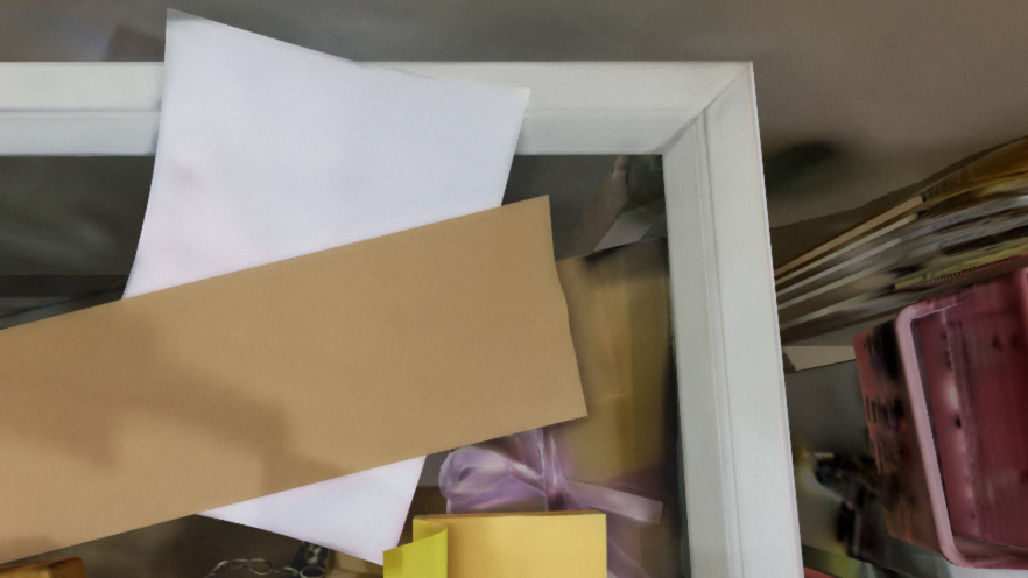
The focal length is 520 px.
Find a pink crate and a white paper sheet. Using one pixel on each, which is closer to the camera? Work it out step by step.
Pink crate: pixel (899, 376), depth ≈ 45.7 cm
White paper sheet: pixel (276, 143), depth ≈ 24.6 cm
Depths: 24.6 < 45.7
Closer to the camera: white paper sheet
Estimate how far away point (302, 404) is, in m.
0.238
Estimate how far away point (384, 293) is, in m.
0.246
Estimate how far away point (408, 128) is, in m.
0.247
